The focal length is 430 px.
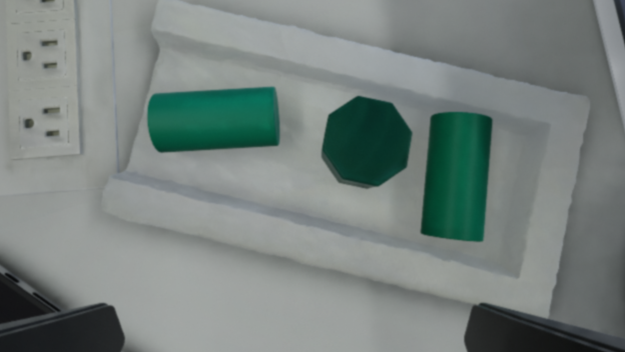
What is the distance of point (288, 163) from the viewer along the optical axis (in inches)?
9.02

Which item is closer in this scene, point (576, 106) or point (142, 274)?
point (576, 106)

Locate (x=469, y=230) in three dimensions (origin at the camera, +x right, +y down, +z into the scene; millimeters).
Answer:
(72, 25, 198)

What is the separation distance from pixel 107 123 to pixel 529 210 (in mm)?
227

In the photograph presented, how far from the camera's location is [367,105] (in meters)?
0.190

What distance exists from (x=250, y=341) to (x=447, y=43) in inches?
7.75

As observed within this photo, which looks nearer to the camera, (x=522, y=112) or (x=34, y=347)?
(x=34, y=347)

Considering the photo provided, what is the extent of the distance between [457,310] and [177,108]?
0.178m

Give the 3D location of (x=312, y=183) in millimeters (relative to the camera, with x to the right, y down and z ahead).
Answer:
(0, 4, 229)

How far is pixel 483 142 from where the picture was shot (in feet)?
0.661

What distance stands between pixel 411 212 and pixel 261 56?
0.365 ft

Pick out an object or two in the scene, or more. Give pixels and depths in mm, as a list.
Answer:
- green block (367, 158): 188 mm
- green cylinder (232, 128): 203 mm

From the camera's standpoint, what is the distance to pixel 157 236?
0.787 ft

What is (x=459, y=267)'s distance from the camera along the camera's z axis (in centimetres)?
20.9

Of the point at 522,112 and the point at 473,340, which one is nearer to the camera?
the point at 473,340

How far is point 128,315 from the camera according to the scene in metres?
0.238

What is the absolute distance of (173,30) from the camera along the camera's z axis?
217 millimetres

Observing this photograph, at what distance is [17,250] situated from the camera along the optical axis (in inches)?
9.47
